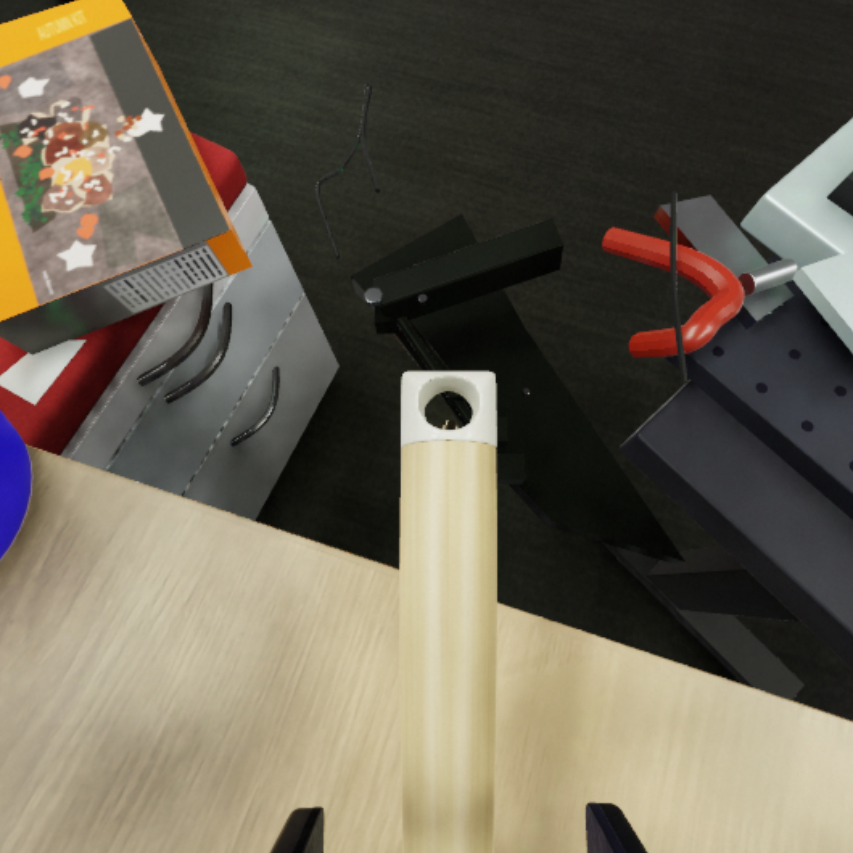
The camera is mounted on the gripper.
<question>For a straight-on approach to point x=826, y=601, what lateral and vertical repositioning does the gripper need first? Give it in cm. A rough figure will do. Leave out the unit. Count right and up as positive.</question>
<answer>[16, 3]</answer>
<question>how far from point x=366, y=829 are the gripper tips right now
Give it in cm. A rough figure will do. Leave out the unit.</question>
<answer>9</answer>
<question>How far must the end effector move forward until its tips are level with point x=826, y=601? Give it in cm. A rough figure will do. Leave out the unit.</question>
<answer>9</answer>
